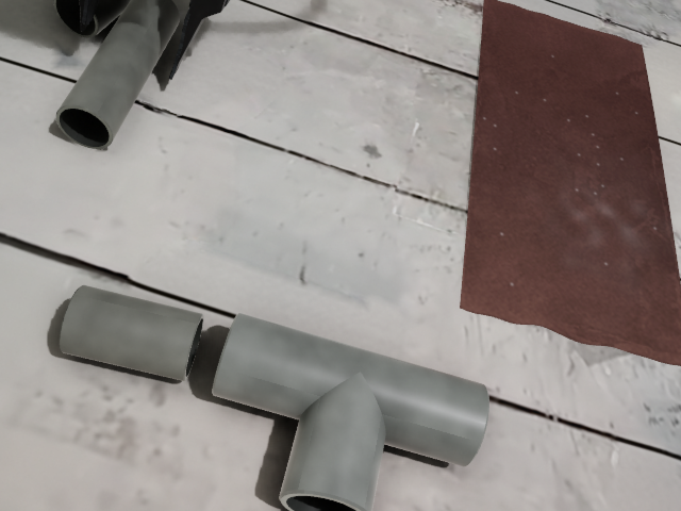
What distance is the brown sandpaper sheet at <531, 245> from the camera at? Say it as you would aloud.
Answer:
two hundred eighty millimetres
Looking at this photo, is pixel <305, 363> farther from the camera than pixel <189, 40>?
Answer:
no
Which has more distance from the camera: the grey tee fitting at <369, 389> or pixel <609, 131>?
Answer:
pixel <609, 131>
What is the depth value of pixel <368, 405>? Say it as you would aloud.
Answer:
one hundred ninety-seven millimetres
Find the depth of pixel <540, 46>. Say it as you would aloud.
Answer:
three hundred sixty-two millimetres
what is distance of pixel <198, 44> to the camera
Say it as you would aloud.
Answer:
three hundred eight millimetres
